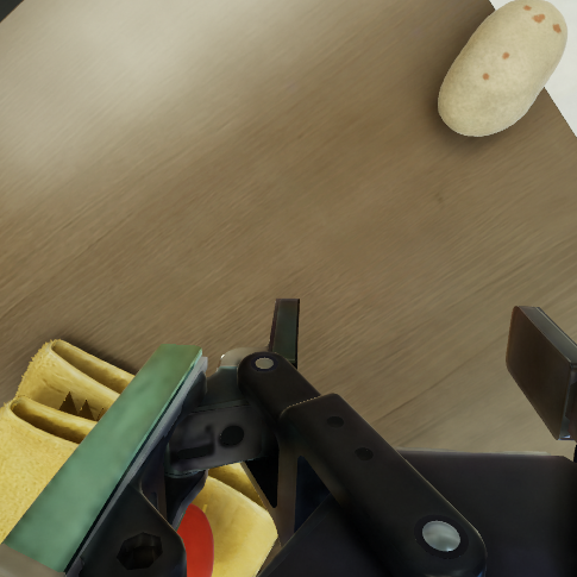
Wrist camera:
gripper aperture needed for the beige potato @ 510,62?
3.7 cm.
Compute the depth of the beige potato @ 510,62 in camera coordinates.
21.4 cm.
